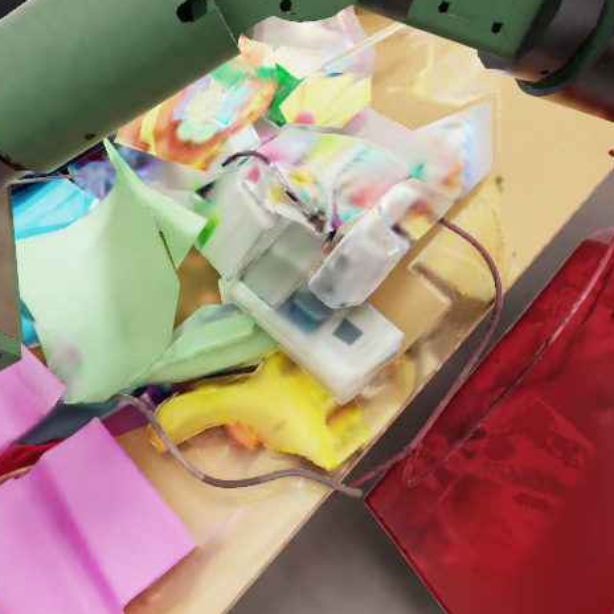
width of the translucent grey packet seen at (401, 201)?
1.6 inches.
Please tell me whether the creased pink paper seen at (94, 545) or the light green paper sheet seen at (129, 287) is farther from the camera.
The light green paper sheet.
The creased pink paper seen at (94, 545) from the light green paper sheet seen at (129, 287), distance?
7.1 inches.
